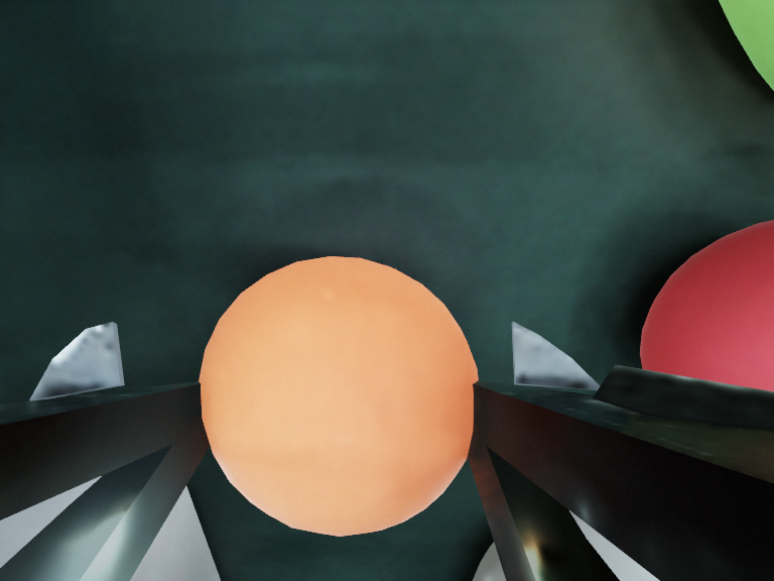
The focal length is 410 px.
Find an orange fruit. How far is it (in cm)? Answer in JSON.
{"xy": [332, 393], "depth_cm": 6.1}
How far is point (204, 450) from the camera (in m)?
0.078
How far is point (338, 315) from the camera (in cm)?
6.6
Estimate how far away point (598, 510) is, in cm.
3.7
